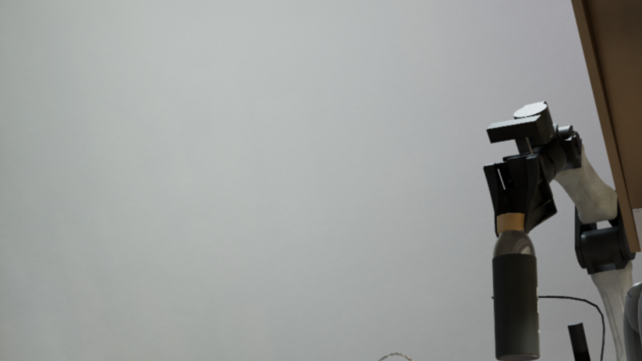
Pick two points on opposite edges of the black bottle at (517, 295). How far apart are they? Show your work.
Physical size ≈ 7.1 cm
Endpoints: (493, 297), (538, 295)
Apparent size = √((538 − 493)² + (297 − 295)²) = 45 px
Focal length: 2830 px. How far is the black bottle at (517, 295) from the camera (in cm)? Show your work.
Distance = focal length × physical size / apparent size = 2830 × 7.1 / 45 = 446.5 cm
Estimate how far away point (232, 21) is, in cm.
608.7
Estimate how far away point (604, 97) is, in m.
3.816
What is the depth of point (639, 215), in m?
3.827
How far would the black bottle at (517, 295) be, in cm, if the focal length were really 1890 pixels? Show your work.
Distance = focal length × physical size / apparent size = 1890 × 7.1 / 45 = 298.2 cm
